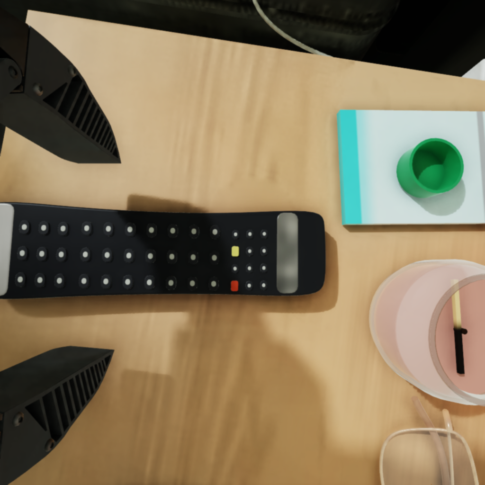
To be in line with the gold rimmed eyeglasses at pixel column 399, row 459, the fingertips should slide 16 cm right.
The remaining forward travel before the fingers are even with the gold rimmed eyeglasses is 3 cm.
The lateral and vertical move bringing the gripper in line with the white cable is 9 cm right and 22 cm up.
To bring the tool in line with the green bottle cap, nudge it right.
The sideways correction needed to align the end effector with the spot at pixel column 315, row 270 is 11 cm right.
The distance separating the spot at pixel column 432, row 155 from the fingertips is 19 cm.
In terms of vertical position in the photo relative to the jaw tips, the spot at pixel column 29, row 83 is further up.
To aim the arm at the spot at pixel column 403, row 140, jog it 16 cm right and 7 cm up.
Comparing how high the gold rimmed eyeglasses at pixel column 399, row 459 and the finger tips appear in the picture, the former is lower.
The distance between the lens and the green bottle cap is 19 cm.
